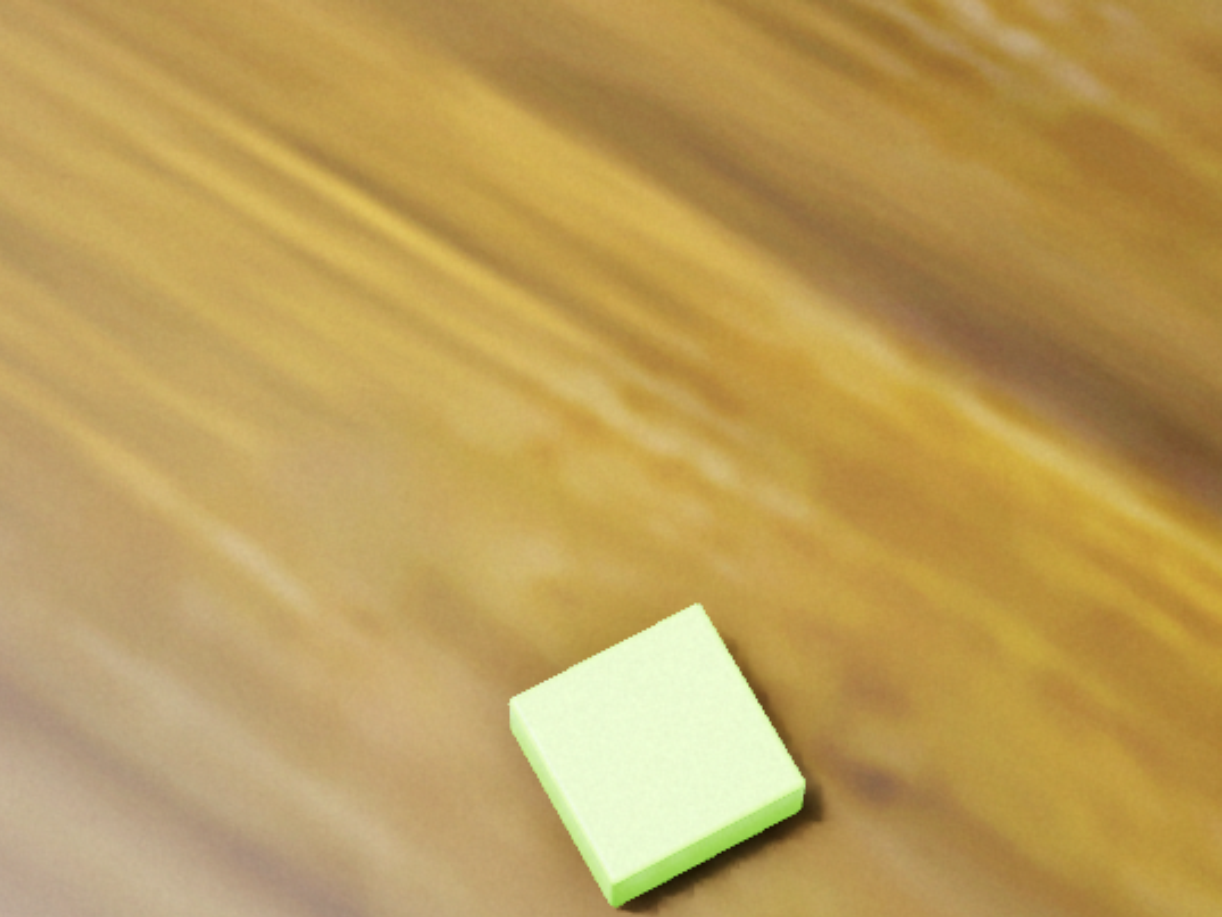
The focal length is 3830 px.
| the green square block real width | 1.1 in |
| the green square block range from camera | 18.5 in |
